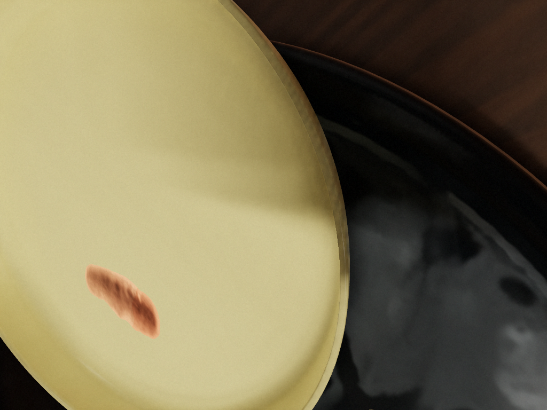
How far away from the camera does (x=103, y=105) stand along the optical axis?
0.602ft

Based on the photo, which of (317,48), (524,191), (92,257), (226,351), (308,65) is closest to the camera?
(524,191)

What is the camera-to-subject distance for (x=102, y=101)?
0.183 metres

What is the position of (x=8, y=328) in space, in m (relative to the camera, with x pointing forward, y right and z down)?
(0.233, -0.116, 0.054)

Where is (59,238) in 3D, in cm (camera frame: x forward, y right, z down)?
(21.9, -8.9, 1.4)

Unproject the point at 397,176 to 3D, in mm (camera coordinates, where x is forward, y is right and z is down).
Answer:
(155, 36, -8)

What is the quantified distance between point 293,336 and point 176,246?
5.2 centimetres

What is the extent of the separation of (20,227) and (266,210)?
12.9 centimetres

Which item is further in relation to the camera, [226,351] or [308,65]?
[226,351]

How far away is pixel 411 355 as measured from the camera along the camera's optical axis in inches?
6.32

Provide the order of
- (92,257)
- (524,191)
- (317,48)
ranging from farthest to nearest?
(92,257)
(317,48)
(524,191)

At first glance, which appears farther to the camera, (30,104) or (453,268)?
(30,104)

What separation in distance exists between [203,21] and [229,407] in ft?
0.447

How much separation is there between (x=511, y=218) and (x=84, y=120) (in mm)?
144

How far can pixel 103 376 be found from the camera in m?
0.230

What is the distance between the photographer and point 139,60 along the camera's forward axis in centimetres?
17.0

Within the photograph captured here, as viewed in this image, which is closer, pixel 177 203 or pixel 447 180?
pixel 447 180

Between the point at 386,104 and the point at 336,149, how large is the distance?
3.3 cm

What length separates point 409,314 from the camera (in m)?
0.159

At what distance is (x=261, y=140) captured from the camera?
156 millimetres

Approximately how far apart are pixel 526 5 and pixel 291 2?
70 mm

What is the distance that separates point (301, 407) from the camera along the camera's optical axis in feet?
0.522

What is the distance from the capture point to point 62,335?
0.779ft
